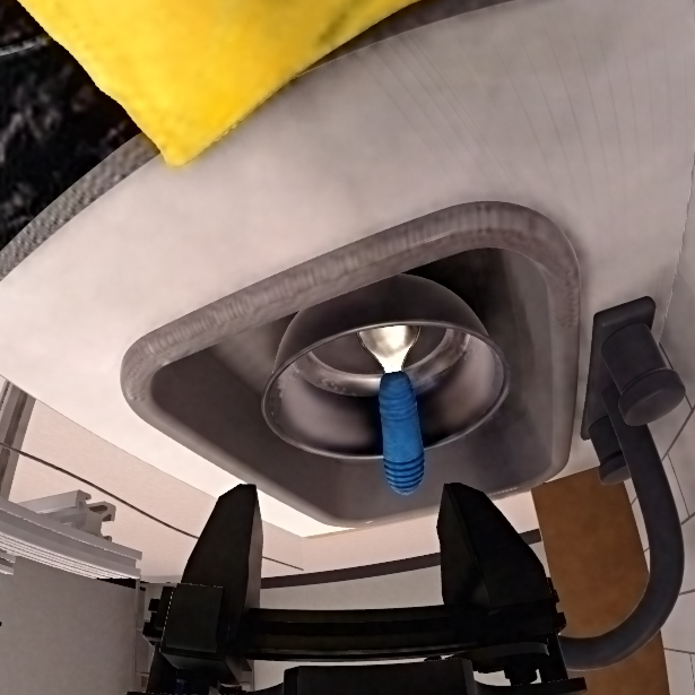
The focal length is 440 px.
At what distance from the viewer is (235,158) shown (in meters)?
0.10

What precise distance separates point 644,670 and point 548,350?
0.24 metres

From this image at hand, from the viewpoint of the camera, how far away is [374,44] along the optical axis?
0.08 m

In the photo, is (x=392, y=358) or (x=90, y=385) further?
(x=392, y=358)

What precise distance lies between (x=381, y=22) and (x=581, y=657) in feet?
0.74

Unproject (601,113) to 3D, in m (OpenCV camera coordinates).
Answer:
(0.066, -0.061, 0.090)

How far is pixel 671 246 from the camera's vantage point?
12.5 cm

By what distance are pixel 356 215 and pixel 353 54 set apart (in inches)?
1.71

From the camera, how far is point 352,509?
12.38 inches

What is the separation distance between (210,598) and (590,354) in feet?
0.55

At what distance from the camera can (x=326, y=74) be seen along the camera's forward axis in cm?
8.3

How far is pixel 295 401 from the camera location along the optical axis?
0.24m

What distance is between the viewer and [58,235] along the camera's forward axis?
105 mm

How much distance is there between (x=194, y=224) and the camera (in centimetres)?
11.0

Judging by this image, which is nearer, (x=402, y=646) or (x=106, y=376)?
(x=402, y=646)

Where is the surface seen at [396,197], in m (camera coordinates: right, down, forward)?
(0.013, -0.039, 0.110)

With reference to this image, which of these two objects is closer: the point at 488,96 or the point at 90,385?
the point at 488,96
